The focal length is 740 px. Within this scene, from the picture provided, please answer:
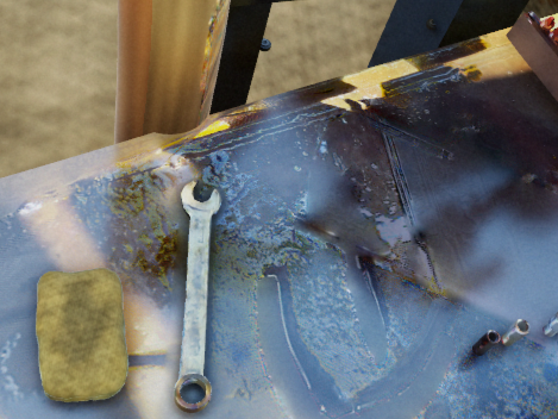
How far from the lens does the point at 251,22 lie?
952 millimetres

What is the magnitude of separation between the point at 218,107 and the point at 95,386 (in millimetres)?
597

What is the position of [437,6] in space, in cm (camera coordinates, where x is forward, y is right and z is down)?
(112.9, 24.2, -31.1)

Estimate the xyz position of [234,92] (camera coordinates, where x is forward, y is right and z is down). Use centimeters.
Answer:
(106.6, -6.3, -16.7)

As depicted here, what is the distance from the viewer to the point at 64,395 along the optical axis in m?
0.552

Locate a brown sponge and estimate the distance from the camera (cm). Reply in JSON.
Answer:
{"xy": [100, 362], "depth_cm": 56.5}

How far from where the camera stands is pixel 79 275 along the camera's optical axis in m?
0.601

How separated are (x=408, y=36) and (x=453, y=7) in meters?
0.135

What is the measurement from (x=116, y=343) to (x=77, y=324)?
33 mm

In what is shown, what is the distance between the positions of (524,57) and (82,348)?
59.0cm

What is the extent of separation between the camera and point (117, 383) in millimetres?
562

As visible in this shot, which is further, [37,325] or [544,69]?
[544,69]

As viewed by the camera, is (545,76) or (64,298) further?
(545,76)

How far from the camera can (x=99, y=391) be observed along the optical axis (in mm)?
557

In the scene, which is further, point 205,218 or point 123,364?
point 205,218

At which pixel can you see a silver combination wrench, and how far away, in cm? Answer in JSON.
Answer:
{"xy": [199, 292], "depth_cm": 62.3}

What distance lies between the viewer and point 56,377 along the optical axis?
55.4 cm

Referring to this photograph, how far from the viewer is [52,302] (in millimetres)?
583

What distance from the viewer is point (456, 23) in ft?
3.646
